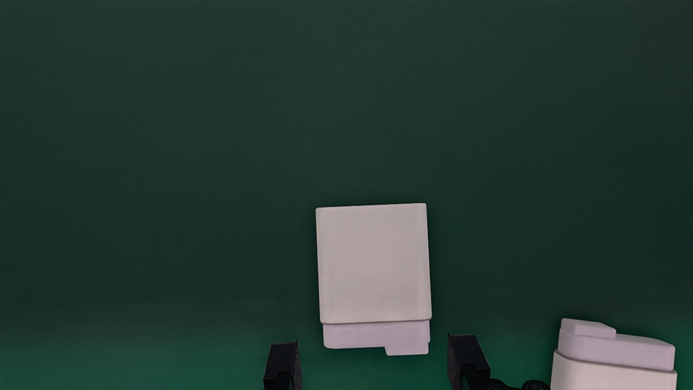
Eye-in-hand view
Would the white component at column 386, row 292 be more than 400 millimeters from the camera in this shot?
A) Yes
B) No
B)

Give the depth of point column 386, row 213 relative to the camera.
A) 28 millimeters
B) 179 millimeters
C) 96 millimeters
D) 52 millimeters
B)

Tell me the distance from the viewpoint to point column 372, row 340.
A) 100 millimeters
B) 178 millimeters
B)

